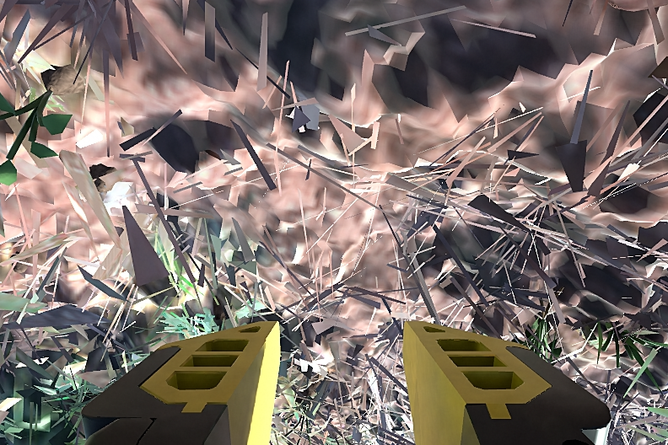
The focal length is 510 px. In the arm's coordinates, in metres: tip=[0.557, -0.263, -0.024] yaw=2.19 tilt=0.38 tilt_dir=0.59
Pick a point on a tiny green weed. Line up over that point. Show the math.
Tiny green weed: pixel (55, 121)
Where the gripper would land: (341, 185)
Gap right in the image: about -0.081 m
Gap up in the image: about 0.057 m
Image right, in the arm's axes = (cos(yaw), sin(yaw)) = (cos(2.19), sin(2.19)) = (-0.580, 0.814)
Image up, in the arm's axes = (-sin(yaw), cos(yaw)) = (-0.814, -0.580)
Move = gap right * image right + gap up * image up = -0.081 * (-0.580, 0.814) + 0.057 * (-0.814, -0.580) = (0.001, -0.099) m
Target = tip + move = (0.557, -0.263) + (0.001, -0.099) = (0.558, -0.362) m
Distance to move = sqrt(0.001^2 + (-0.099)^2) = 0.099 m
Lined up before the move (within 0.02 m)? 0.099 >= 0.02, so no
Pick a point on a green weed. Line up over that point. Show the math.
Green weed: pixel (207, 325)
Where the gripper would land: (341, 185)
Gap right in the image: about -0.066 m
Gap up in the image: about -0.082 m
Image right, in the arm's axes = (cos(yaw), sin(yaw)) = (cos(2.19), sin(2.19)) = (-0.580, 0.814)
Image up, in the arm's axes = (-sin(yaw), cos(yaw)) = (-0.814, -0.580)
Move = gap right * image right + gap up * image up = -0.066 * (-0.580, 0.814) + (-0.082) * (-0.814, -0.580) = (0.105, -0.006) m
Target = tip + move = (0.557, -0.263) + (0.105, -0.006) = (0.662, -0.269) m
Distance to move = sqrt(0.105^2 + (-0.006)^2) = 0.105 m
Lined up before the move (within 0.02 m)? 0.105 >= 0.02, so no
